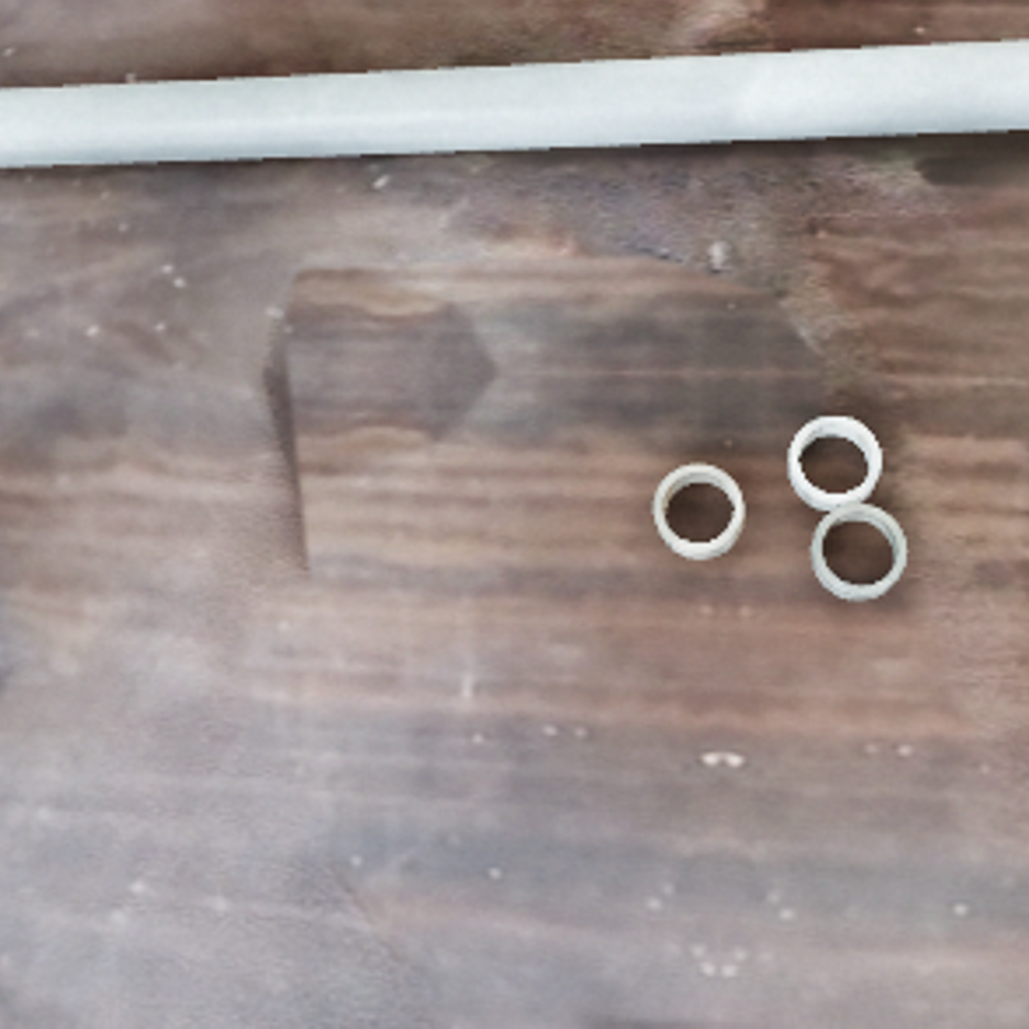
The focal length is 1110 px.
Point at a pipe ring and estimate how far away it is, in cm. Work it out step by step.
Location: (873, 467)
Endpoints: (787, 463), (882, 463)
Apparent span = 882 − 787 = 95 px
Physical span ≈ 2.2 cm
Distance = focal length × physical span / apparent span = 1110 × 2.2 / 95 = 25.7 cm
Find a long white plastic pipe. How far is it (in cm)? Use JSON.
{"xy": [743, 106], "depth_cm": 28.3}
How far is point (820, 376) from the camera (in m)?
0.279
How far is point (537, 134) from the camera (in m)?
0.295
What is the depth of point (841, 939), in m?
0.241
